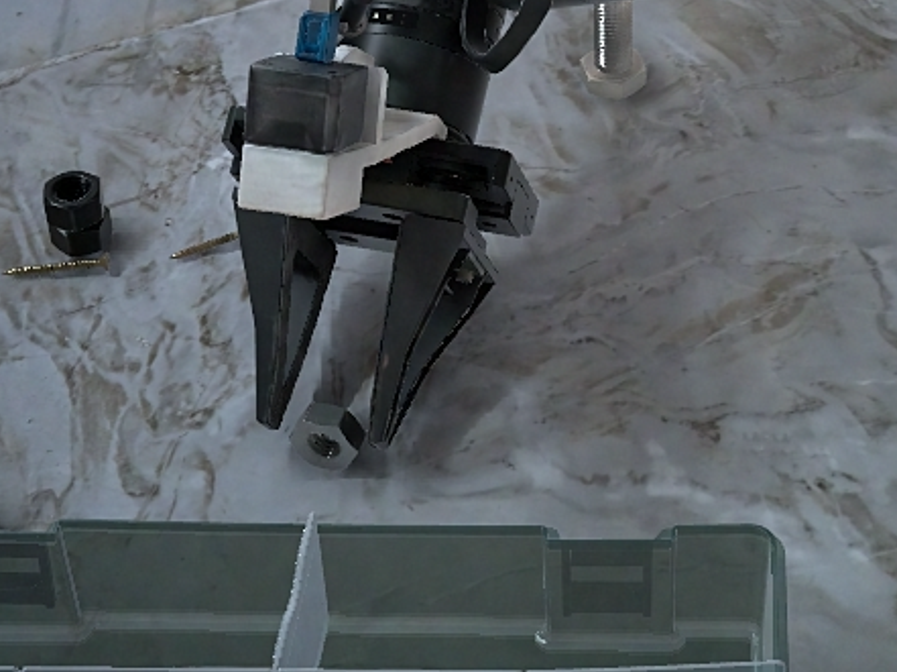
Prompt: Ignore everything else; how wide is the silver nut at (322, 416) in metres?
Response: 0.023

Prompt: How wide does the black nut at (60, 186) measure in metres?
Response: 0.022

Prompt: How far off is the silver nut at (322, 416) from whoever took this picture in metres?
Response: 0.832

Prompt: What's the range from the camera to the black nut at (60, 186) in metres?
Response: 0.922

